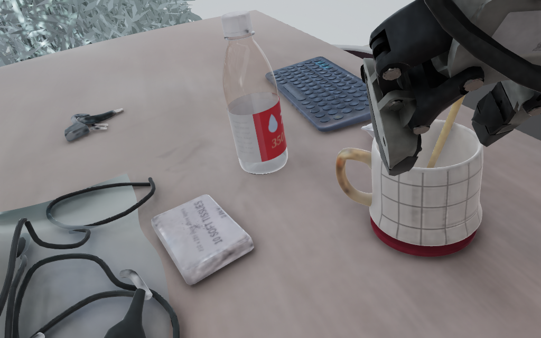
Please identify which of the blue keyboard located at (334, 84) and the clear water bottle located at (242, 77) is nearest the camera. The clear water bottle.
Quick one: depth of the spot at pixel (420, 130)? 18.2 cm.
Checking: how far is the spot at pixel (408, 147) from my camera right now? 19.0 cm.
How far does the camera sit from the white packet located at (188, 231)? 36.1 cm.
